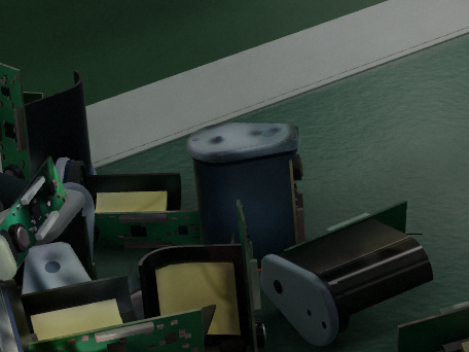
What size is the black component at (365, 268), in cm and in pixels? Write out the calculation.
Actual size ≈ 4.7 cm
Opposite edges: (278, 307), (420, 245)
Size in pixels = √((420 - 278)² + (307 - 245)²) = 155 px
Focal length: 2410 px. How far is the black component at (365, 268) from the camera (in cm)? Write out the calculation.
Distance from the camera = focal length · actual size / size in pixels = 2410 · 4.7 / 155 = 73.1 cm
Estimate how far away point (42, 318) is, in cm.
67.0
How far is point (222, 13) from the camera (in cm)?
101.3
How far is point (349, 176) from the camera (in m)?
0.832
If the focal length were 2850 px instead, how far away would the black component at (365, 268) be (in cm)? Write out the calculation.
Distance from the camera = focal length · actual size / size in pixels = 2850 · 4.7 / 155 = 86.4 cm
